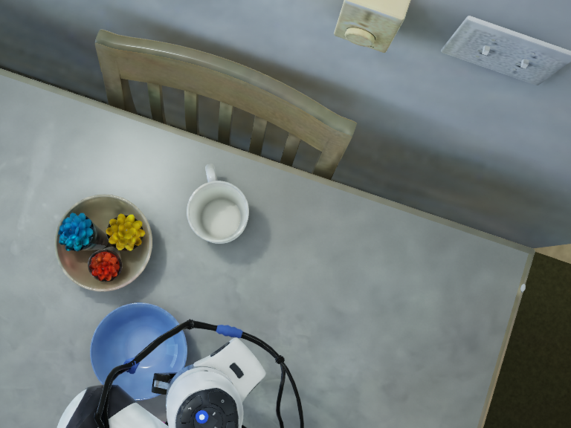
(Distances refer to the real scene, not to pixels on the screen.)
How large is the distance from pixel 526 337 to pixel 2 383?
4.482 feet

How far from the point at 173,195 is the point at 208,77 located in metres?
0.214

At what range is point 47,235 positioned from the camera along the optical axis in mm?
1261

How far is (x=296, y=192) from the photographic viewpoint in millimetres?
1285

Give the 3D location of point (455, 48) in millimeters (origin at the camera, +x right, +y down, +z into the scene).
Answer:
(194, -189, 867)

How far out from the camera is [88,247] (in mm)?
1188

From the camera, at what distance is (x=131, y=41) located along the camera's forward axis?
1.155m

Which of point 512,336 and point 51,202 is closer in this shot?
point 51,202

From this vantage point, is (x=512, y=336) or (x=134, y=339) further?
(x=512, y=336)

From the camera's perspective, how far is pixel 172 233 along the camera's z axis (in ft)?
4.166

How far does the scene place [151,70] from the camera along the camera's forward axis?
1.204 m

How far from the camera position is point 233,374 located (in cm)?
96.6

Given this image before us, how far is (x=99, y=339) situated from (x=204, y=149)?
0.357m

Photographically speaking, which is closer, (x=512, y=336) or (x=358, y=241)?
(x=358, y=241)

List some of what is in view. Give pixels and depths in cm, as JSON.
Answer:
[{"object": "white mug", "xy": [214, 213], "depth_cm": 126.8}, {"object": "wooden chair", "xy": [181, 64], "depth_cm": 116.6}]

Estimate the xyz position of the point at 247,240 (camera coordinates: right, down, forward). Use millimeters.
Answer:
(-64, 44, 1274)

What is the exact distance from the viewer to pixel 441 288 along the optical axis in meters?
1.280

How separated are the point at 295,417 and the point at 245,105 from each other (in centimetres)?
51.8
